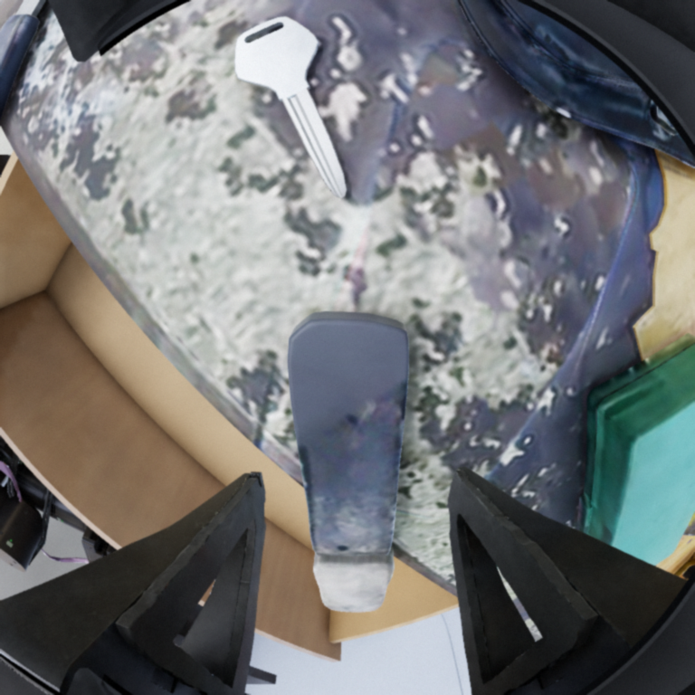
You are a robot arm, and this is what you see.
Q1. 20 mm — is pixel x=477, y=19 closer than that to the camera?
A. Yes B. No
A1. B. No

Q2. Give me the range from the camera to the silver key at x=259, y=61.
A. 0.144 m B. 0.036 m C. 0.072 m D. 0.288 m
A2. C. 0.072 m

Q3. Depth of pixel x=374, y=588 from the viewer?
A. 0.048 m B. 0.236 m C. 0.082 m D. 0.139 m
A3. D. 0.139 m

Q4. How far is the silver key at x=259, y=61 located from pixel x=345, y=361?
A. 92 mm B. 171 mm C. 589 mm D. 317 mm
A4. A. 92 mm

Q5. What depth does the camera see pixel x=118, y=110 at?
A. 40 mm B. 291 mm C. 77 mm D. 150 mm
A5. C. 77 mm

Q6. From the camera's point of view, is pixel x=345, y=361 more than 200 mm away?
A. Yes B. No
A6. B. No

